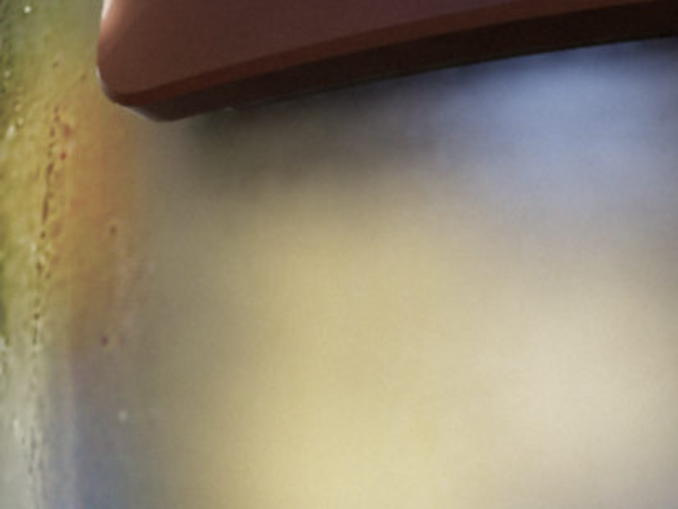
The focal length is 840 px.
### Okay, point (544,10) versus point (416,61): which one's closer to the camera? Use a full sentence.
Point (544,10) and point (416,61) differ in depth, and the closer of them is point (544,10).

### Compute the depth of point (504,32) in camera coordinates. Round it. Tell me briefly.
The depth of point (504,32) is 24 cm.

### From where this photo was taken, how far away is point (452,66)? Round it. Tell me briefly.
The picture puts point (452,66) at a depth of 31 cm.

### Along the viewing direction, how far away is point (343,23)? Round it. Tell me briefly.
Point (343,23) lies at roughly 26 cm from the camera.

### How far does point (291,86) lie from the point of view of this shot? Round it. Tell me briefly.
The picture puts point (291,86) at a depth of 29 cm.

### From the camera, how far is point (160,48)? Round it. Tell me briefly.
The range from the camera to point (160,48) is 31 cm.

